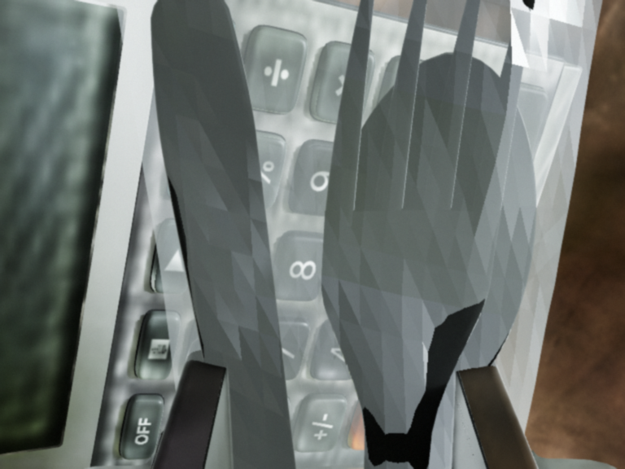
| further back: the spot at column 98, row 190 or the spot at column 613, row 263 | the spot at column 613, row 263 |
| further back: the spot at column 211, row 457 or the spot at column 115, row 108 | the spot at column 115, row 108 |
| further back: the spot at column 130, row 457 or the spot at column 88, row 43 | the spot at column 130, row 457 |
